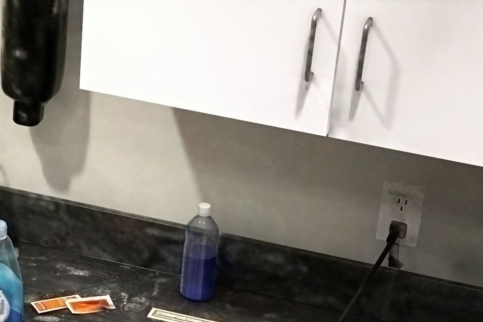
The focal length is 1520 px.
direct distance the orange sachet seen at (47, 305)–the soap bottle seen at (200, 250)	29 centimetres
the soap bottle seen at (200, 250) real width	6 centimetres
